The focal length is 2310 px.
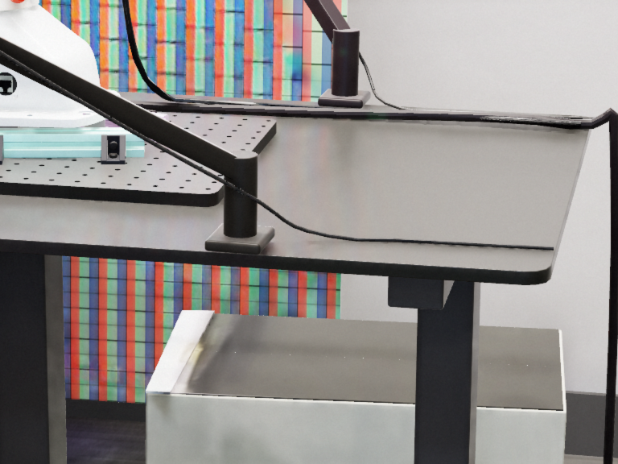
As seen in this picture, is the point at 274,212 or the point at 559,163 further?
the point at 559,163

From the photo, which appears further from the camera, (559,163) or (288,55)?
(288,55)

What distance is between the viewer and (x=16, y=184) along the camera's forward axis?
2.20 metres

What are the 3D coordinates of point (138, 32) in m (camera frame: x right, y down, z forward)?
(-0.232, -0.272, 3.151)

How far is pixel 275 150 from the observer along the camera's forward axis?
2379 millimetres

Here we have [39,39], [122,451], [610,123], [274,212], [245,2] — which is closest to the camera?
[274,212]

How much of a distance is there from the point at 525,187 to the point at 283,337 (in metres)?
0.85

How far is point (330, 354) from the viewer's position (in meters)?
2.98

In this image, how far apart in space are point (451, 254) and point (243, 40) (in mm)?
1157

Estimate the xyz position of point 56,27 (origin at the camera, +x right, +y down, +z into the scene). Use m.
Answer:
(-0.254, -0.205, 2.323)

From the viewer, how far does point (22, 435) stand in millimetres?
2408

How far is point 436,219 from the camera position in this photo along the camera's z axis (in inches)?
84.11

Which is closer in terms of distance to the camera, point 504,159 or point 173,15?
point 504,159

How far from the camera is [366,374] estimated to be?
291.4 centimetres

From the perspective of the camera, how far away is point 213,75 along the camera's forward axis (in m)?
3.15

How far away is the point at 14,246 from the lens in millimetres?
2064

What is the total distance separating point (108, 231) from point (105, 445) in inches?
59.63

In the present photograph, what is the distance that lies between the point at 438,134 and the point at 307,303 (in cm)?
78.4

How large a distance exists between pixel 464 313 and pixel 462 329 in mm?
17

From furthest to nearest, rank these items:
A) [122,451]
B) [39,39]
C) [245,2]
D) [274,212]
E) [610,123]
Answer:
[122,451] > [245,2] > [610,123] > [39,39] > [274,212]

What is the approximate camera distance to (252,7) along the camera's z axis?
3.12 m

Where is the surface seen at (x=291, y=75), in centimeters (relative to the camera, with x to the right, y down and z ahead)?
(-2.3, -21.2, 313.1)

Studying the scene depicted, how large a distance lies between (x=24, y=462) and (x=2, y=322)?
15.4 cm
